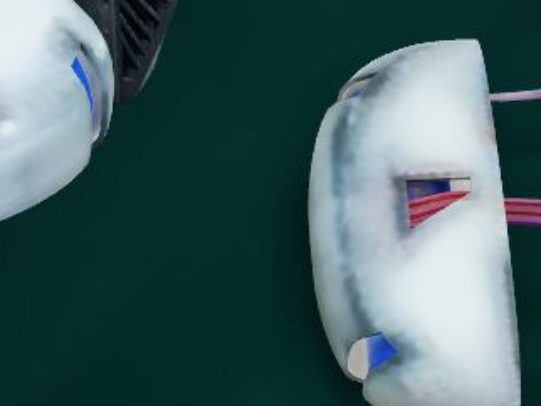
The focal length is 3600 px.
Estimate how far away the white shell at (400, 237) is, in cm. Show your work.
Real span ~ 4.3 cm
Edge pixels: (309, 232), (508, 245)
Span in the image = sqrt((508 - 309)**2 + (245 - 232)**2) = 199 px
Depth = focal length * real span / span in the image = 3600 * 4.3 / 199 = 77.8 cm
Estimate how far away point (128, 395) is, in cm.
75.0
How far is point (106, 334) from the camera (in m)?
0.76
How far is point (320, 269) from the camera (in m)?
0.76
